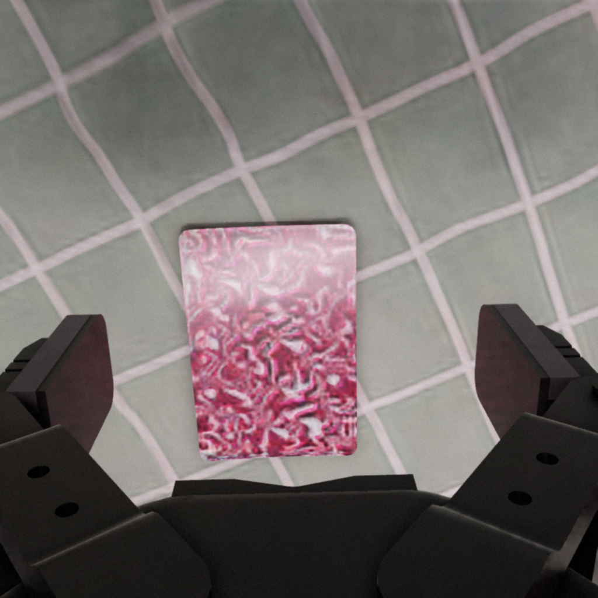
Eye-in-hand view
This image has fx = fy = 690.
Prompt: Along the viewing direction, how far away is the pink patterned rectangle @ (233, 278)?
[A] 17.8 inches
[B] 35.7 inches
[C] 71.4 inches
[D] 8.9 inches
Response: [D] 8.9 inches

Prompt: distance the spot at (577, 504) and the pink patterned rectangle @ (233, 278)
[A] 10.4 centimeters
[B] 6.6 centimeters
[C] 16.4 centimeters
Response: [C] 16.4 centimeters

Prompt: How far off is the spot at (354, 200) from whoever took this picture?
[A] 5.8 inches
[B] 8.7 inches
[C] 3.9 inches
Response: [B] 8.7 inches

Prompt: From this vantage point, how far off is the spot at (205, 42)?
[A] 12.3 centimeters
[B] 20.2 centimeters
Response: [B] 20.2 centimeters

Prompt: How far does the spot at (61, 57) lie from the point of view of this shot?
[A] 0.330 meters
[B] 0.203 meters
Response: [B] 0.203 meters

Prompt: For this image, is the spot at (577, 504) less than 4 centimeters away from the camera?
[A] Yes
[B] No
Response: [B] No

